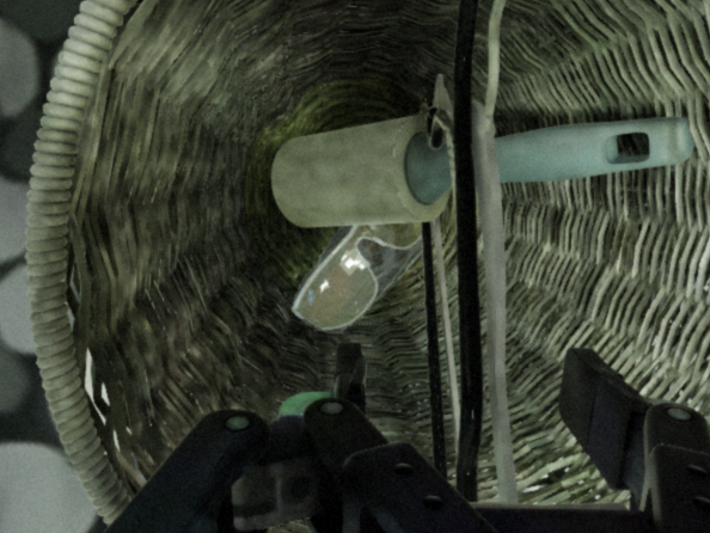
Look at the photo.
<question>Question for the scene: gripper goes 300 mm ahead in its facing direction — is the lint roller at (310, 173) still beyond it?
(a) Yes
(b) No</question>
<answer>b</answer>
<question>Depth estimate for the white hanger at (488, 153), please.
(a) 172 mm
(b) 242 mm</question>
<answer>a</answer>
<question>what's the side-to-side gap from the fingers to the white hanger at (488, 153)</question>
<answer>Right 9 mm.</answer>
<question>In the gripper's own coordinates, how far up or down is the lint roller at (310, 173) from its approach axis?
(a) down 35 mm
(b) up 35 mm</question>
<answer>b</answer>
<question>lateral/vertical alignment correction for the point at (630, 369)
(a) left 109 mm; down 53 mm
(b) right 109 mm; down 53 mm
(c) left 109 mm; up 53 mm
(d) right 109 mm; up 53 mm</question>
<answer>b</answer>
